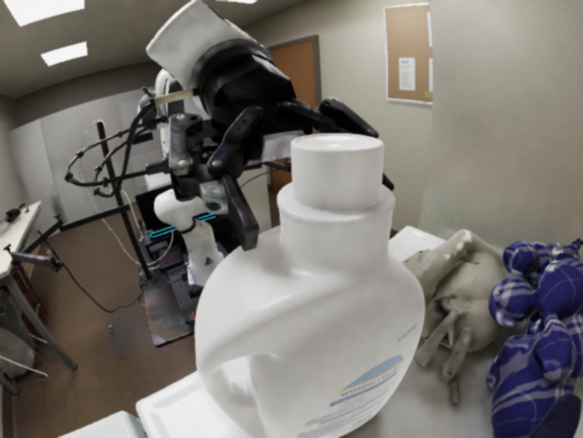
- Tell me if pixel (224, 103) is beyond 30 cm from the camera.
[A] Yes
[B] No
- B
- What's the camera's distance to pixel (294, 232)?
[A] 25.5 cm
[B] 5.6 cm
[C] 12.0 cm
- C
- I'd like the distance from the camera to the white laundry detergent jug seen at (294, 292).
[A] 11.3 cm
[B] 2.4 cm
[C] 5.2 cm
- A
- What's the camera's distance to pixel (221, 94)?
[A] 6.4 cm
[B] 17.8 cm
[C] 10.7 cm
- B
